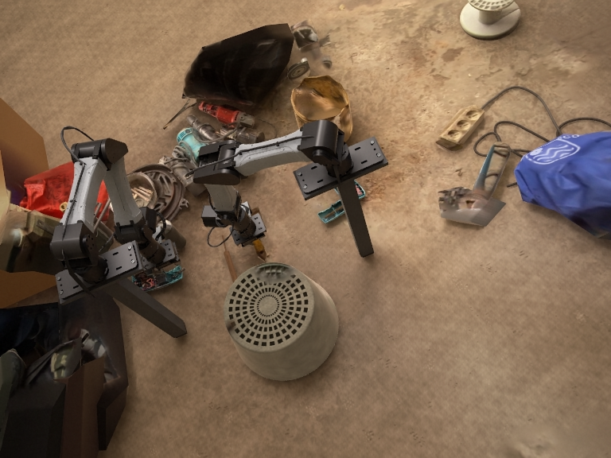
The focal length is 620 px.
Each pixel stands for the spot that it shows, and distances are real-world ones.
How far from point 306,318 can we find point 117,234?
1.797 feet

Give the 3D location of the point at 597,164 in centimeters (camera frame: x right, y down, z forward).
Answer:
(82.1, -18.2, 175.0)

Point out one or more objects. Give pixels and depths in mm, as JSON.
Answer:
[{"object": "tapered perforated-top container", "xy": [274, 344], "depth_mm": 1621}, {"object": "beige power strip", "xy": [472, 114], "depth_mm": 1977}]

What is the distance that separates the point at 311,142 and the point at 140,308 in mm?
685

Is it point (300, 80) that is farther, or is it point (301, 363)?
point (300, 80)

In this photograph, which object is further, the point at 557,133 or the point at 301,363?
the point at 557,133

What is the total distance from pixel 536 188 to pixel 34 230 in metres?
1.401

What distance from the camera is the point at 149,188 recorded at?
2107 mm

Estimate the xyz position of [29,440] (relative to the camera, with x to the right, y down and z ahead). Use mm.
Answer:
(-685, 525, 1544)

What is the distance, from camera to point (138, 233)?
164.3cm

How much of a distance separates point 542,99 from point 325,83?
69.0 centimetres

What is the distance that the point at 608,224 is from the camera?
170.2cm

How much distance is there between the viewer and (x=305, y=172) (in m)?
1.454

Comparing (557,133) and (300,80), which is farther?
(300,80)

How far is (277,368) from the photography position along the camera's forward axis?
1705mm

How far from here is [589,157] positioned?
5.776 ft

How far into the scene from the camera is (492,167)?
184.9 cm

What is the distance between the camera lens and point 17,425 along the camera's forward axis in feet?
5.035
